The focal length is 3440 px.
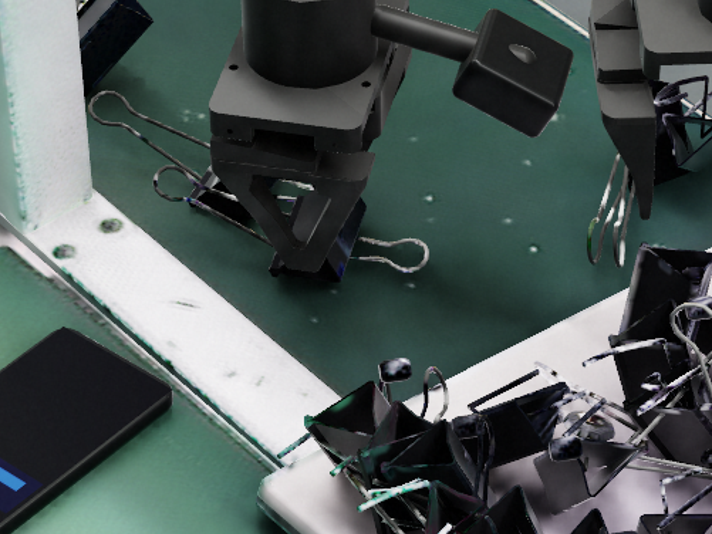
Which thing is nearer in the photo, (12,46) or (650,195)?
(650,195)

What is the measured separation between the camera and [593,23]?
4.375 ft

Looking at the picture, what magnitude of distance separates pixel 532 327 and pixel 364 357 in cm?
7.5

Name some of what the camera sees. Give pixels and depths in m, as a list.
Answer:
- white upright post (14, 118): 1.495 m
- clip (115, 29): 1.593 m

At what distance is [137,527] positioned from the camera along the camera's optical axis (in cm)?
140.4

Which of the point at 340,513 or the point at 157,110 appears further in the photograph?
the point at 157,110

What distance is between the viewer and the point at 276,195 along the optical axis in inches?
61.21

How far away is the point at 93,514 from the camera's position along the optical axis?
141.0cm

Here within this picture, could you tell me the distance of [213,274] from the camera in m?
1.516

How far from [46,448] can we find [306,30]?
0.204 m

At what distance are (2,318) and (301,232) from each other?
0.137 meters

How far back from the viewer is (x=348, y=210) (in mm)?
1452

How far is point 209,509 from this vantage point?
141.1 centimetres

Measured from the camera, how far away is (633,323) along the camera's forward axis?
1430mm

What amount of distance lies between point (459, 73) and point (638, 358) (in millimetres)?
144

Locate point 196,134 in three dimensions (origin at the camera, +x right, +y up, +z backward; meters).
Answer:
(-0.074, 0.062, -1.593)

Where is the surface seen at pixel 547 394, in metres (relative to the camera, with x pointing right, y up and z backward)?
(0.076, -0.051, -1.366)

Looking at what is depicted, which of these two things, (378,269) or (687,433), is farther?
(378,269)
